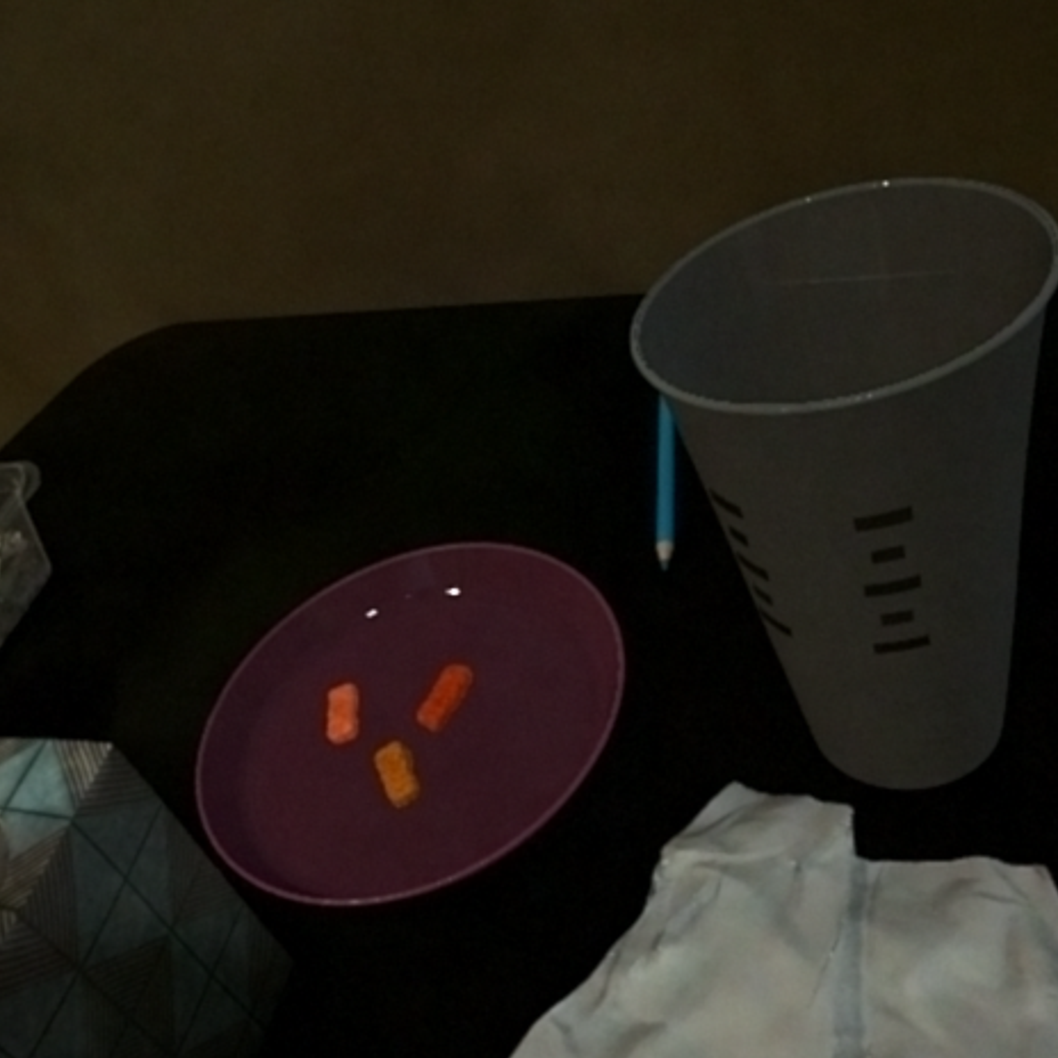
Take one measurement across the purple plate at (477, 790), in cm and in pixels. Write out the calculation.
Physical size ~ 18.8 cm
Edges: (205, 828), (617, 622)
Size in the image = sqrt((617 - 205)**2 + (828 - 622)**2) = 461 px
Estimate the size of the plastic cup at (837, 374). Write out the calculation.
Physical size ~ 14.9 cm
Edges: (795, 692), (863, 182)
Size in the image = sqrt((863 - 795)**2 + (692 - 182)**2) = 515 px
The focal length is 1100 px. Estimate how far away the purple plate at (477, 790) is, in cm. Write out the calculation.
Distance from the camera = focal length * physical size / size in the image = 1100 * 18.8 / 461 = 44.9 cm
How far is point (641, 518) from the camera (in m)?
0.506
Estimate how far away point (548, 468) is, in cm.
56.2
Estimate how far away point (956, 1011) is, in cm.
30.3
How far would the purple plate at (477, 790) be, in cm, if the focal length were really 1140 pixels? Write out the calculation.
Distance from the camera = focal length * physical size / size in the image = 1140 * 18.8 / 461 = 46.5 cm
